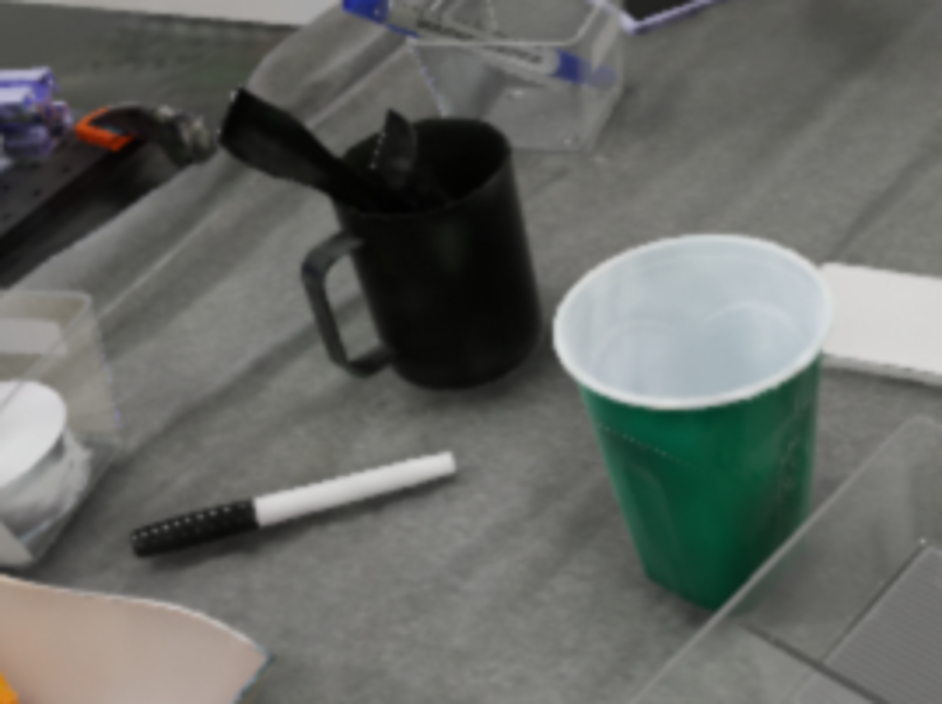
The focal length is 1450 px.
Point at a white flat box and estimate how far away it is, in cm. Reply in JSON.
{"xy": [898, 327], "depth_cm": 65.9}
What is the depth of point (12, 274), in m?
0.814
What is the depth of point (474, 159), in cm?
67.7
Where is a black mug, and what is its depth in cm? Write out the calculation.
Location: (453, 334)
Edges: (301, 282), (528, 238)
Size in pixels = sqrt((528 - 301)^2 + (282 - 238)^2) = 231 px
Physical size: about 10.0 cm
Distance = focal length * physical size / size in pixels = 1450 * 10.0 / 231 = 62.8 cm
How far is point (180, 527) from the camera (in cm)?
60.1
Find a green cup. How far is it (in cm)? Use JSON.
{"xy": [698, 450], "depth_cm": 48.2}
